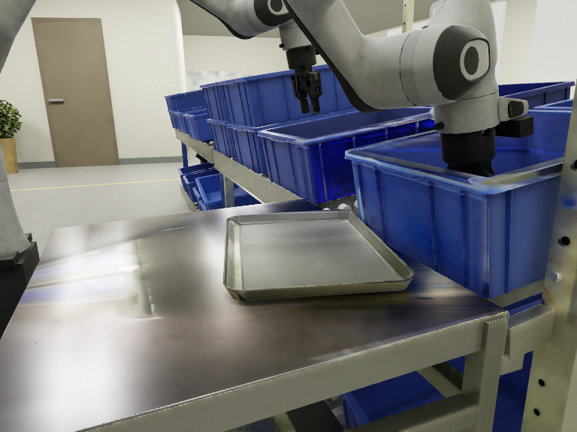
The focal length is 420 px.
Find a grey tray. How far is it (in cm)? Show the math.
Pixel: (334, 257)
Edges: (223, 259), (390, 248)
Size in pixels = √((390 - 223)² + (259 - 248)²) = 167 px
Physical size ≈ 26.5 cm
Distance = focal length × physical size / size in pixels = 420 × 26.5 / 167 = 66.6 cm
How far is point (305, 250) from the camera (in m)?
0.718
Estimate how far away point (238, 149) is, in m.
1.714
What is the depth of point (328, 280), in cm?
60.0
